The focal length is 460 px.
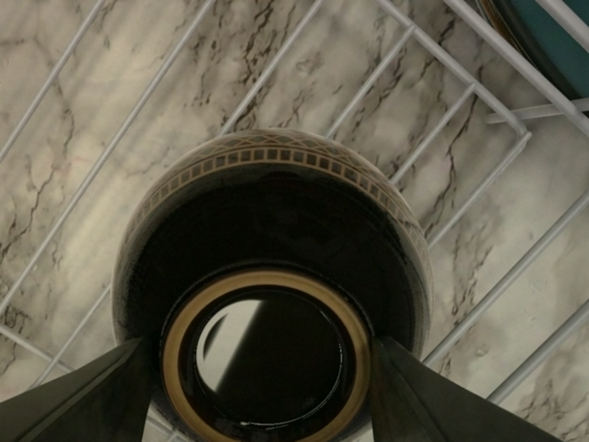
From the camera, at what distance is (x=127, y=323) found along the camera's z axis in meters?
0.125

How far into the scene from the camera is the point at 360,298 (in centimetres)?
11.7

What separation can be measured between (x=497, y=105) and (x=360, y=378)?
0.371ft

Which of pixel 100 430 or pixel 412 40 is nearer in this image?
pixel 100 430

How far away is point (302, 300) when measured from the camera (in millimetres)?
115

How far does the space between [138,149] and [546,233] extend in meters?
0.160

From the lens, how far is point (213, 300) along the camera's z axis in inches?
4.37

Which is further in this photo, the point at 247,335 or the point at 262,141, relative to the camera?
the point at 262,141

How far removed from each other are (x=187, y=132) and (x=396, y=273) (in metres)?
0.113

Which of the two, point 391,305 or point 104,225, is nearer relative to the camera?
point 391,305

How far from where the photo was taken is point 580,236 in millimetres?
207

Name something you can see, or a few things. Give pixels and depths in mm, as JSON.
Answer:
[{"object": "white wire dish rack", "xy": [579, 117], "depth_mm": 141}]

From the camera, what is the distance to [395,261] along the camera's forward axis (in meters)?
0.124

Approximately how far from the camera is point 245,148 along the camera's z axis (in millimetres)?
136

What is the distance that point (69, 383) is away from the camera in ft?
0.288

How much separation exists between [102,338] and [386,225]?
0.159 meters

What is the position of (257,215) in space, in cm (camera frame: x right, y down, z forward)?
(-0.9, -0.1, 11.7)

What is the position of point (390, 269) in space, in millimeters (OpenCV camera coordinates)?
(26, 13, 122)
